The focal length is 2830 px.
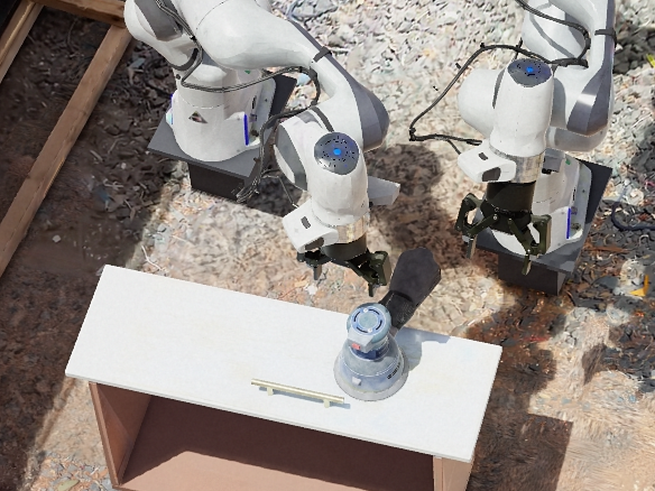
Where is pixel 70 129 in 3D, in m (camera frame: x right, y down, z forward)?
(-0.486, -0.219, 5.352)

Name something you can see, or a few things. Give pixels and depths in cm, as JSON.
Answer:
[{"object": "open box", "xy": [174, 350], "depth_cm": 468.0}]

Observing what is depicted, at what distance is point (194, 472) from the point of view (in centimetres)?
496.6

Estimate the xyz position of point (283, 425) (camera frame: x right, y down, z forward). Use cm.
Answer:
(-7.8, 31.8, 501.0)

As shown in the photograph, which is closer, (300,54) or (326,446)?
(300,54)

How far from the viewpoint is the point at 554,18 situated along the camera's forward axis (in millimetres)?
4533

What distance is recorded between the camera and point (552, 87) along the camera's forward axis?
170.48 inches

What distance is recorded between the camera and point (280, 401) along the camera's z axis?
4615 mm

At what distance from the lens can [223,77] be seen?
195.16 inches

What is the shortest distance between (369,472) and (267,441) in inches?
7.56

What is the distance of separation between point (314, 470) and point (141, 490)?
30.4 centimetres

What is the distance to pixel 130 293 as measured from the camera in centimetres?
474.7

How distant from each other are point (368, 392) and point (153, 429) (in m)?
0.568

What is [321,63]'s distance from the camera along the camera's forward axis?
4.356 metres

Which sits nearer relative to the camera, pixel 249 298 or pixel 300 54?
pixel 300 54

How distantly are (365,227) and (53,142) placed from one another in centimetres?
117.3

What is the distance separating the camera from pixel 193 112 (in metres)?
5.029
